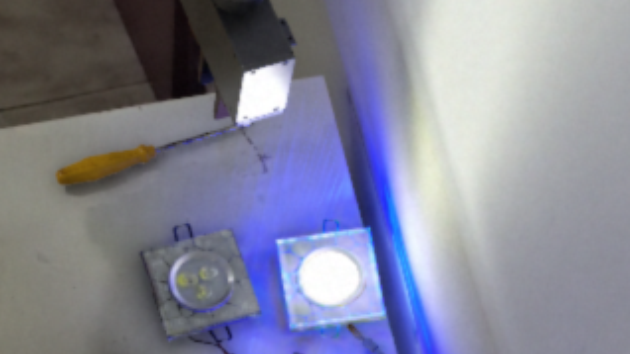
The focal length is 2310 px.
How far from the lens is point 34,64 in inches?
114.16

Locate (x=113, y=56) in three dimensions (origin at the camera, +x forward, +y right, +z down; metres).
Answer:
(2.913, -0.254, -0.153)

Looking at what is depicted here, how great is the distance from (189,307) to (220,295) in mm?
29

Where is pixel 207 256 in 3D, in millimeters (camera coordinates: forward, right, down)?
(1938, -91, 67)

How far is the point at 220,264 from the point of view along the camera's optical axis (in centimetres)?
193.6

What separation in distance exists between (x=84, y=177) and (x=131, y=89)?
3.047 feet

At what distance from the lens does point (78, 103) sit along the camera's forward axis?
9.437ft

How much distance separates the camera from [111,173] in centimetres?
197.9

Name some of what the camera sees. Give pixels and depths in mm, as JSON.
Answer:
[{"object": "yellow handled screwdriver", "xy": [86, 173], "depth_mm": 1968}, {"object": "unlit square spotlight", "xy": [189, 297], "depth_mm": 1920}, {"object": "lit square spotlight", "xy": [312, 269], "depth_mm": 1941}]

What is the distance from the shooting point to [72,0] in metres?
2.949

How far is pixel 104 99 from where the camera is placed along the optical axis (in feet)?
9.455

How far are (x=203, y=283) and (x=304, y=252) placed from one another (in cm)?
9.1

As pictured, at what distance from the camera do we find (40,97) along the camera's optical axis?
2877 mm

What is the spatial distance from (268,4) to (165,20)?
89.1cm

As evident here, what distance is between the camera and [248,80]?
1800mm
